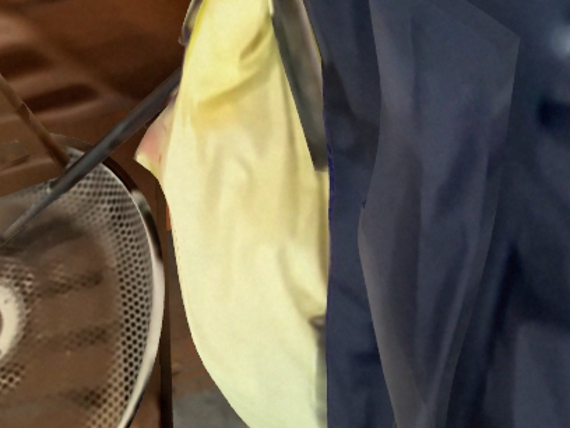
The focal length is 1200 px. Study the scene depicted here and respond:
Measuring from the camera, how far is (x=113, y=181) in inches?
42.24

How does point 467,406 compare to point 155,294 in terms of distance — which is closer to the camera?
point 467,406

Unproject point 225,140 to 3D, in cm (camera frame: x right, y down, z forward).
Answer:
(-3.8, -4.7, 77.4)

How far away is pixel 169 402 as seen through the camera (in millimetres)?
1054

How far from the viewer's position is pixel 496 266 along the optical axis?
19.67 inches

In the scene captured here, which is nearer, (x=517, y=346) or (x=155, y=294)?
(x=517, y=346)

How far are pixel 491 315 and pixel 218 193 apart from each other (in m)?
0.294

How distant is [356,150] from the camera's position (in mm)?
641

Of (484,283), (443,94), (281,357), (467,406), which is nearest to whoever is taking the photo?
(443,94)

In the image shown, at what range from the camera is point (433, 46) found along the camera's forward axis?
42.8 cm

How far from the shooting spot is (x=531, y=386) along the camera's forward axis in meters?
0.484

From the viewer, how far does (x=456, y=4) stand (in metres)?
0.420

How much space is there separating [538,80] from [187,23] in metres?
0.427

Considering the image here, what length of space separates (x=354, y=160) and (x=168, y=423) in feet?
1.524

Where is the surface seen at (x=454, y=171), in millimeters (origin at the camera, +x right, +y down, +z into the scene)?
(63, -16, 446)

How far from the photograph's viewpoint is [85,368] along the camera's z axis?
104.2 cm

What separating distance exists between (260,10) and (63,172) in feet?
1.074
